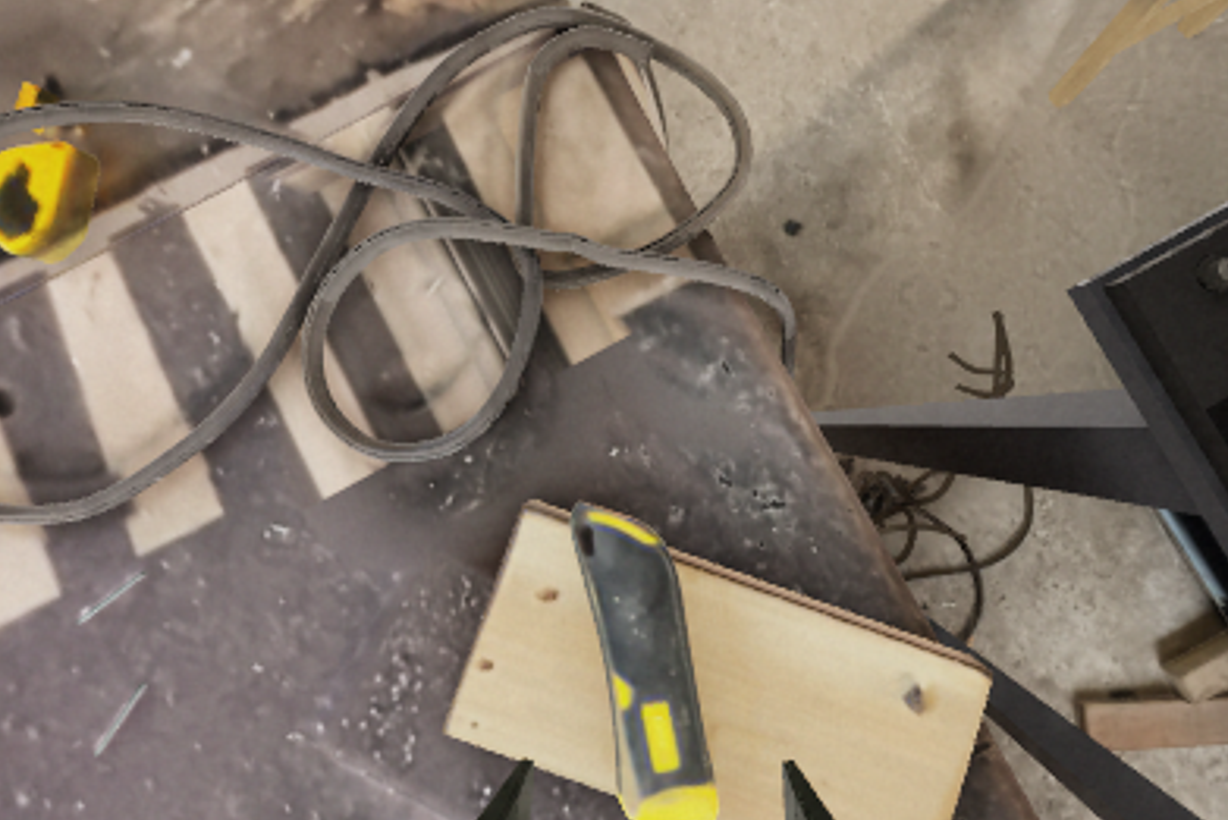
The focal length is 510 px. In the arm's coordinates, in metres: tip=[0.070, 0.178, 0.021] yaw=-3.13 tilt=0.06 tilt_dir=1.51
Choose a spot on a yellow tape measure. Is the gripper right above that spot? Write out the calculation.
Yellow tape measure: at (32, 215)
Going straight down, the gripper lands at: (661, 670)
Gap right in the image ≈ -0.291 m
Gap up in the image ≈ 0.193 m
Image right, in the arm's axes = (cos(yaw), sin(yaw)) = (cos(-3.13), sin(-3.13)) = (-1.000, -0.012)
Image up, in the arm's axes = (-sin(yaw), cos(yaw)) = (0.012, -1.000)
Move = gap right * image right + gap up * image up = -0.291 * (-1.000, -0.012) + 0.193 * (0.012, -1.000) = (0.293, -0.190) m
Goal = tip + move = (0.070, 0.178) + (0.293, -0.190) = (0.363, -0.012) m
Length of the move = sqrt(0.293^2 + (-0.190)^2) = 0.349 m
Lined up (within 0.02 m)? 0.349 >= 0.02, so no
